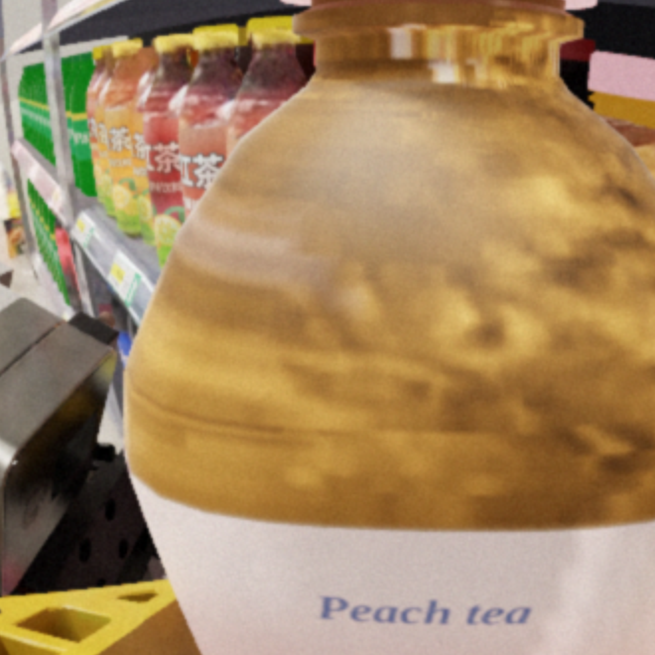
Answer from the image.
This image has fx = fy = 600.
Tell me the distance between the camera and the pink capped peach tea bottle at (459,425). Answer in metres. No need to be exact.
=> 0.05 m.
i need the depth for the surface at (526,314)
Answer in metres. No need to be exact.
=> 0.05 m.
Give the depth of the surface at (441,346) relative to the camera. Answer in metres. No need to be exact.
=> 0.05 m.
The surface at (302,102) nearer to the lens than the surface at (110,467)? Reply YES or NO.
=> YES.
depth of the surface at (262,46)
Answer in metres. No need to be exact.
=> 0.35 m.
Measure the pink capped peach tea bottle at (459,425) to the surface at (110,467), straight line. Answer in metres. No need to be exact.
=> 0.14 m.
